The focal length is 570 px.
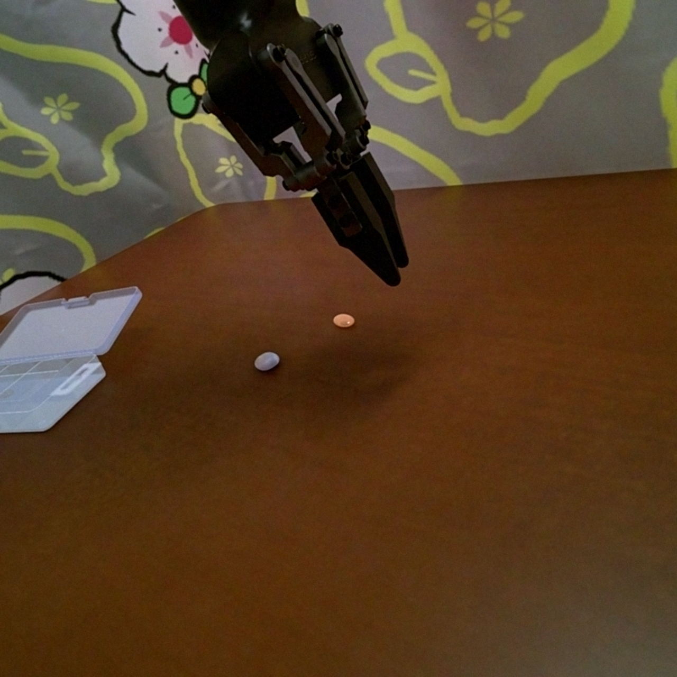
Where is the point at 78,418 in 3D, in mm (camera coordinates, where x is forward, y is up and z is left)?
(382, -53, 174)

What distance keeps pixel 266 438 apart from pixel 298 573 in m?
0.092

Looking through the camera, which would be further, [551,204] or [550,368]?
[551,204]

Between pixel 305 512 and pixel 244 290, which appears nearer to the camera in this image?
pixel 305 512

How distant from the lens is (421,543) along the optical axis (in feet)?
0.695

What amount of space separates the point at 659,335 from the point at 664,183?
0.693 feet

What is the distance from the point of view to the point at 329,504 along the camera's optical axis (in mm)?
244

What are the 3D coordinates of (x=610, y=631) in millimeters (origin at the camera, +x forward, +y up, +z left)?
(166, -85, -79)

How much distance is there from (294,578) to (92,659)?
0.260 ft

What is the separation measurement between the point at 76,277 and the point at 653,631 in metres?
0.709

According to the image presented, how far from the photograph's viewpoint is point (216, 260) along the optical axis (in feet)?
1.968

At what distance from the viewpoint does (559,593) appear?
0.591 ft

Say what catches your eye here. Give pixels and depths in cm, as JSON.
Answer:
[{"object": "clear plastic compartment box", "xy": [62, 374], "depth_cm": 39.1}]

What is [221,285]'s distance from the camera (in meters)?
0.527

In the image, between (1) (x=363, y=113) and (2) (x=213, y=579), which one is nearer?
(2) (x=213, y=579)

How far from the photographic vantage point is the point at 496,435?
250mm

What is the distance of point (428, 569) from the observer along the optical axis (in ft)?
0.662

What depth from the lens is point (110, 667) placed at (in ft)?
0.674
